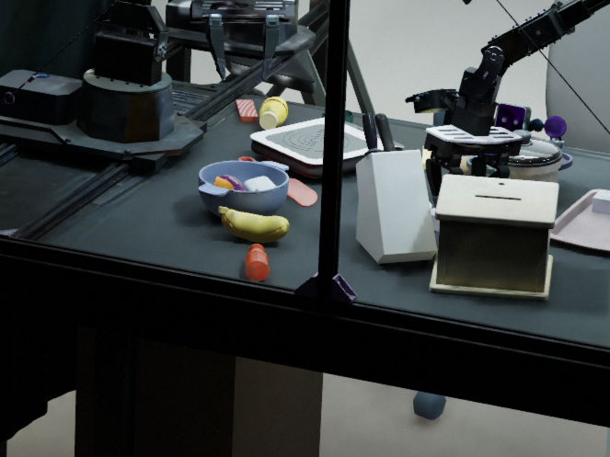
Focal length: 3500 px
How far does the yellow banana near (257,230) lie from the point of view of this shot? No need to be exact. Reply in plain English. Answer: Its depth is about 4.6 m.
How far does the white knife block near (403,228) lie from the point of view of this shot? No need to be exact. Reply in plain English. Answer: Its depth is about 4.5 m.
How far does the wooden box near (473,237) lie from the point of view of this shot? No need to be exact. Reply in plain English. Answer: Its depth is about 4.4 m.
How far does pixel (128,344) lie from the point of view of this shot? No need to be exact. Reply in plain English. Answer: Its depth is about 5.2 m.
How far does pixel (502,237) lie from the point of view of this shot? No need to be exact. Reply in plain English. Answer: Its depth is about 4.4 m.
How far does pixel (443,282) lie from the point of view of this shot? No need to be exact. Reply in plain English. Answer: Its depth is about 4.5 m.
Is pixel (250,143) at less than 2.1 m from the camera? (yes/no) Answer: No.
